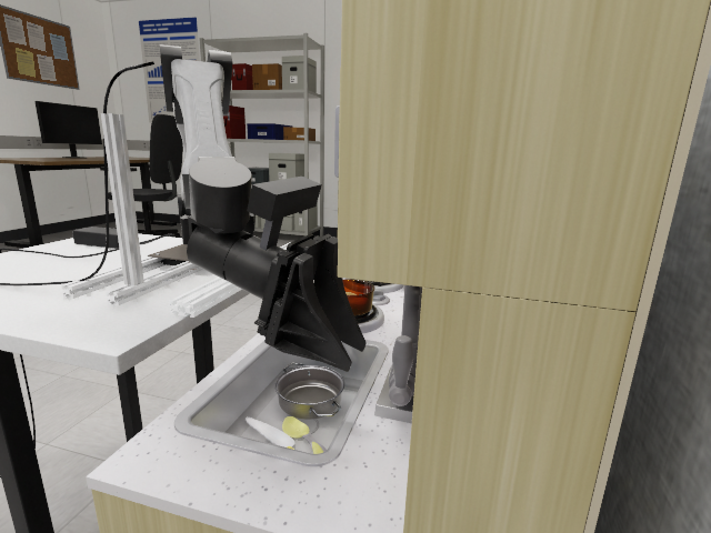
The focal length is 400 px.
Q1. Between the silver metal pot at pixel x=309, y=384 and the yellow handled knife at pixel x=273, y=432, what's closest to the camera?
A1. the yellow handled knife

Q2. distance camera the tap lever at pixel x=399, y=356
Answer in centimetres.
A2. approximately 40.2 centimeters

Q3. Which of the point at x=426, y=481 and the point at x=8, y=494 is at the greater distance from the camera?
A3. the point at x=8, y=494

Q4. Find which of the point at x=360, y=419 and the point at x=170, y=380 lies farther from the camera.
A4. the point at x=170, y=380

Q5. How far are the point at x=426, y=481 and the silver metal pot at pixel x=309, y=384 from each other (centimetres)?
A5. approximately 37.9 centimeters

